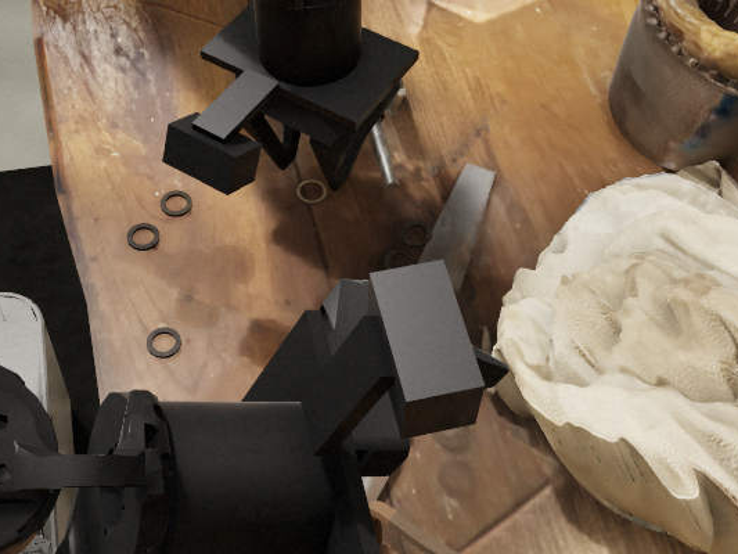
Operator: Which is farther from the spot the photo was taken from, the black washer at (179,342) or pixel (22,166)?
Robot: pixel (22,166)
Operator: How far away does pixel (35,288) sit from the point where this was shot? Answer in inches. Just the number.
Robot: 61.0
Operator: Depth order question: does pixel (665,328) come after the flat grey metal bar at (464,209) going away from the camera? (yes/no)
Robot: No.
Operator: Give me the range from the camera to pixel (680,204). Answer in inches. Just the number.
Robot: 24.2
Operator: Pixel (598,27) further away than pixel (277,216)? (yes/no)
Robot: Yes.
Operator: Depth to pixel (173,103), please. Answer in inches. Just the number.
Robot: 29.3
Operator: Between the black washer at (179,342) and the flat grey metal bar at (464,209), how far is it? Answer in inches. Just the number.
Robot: 7.8
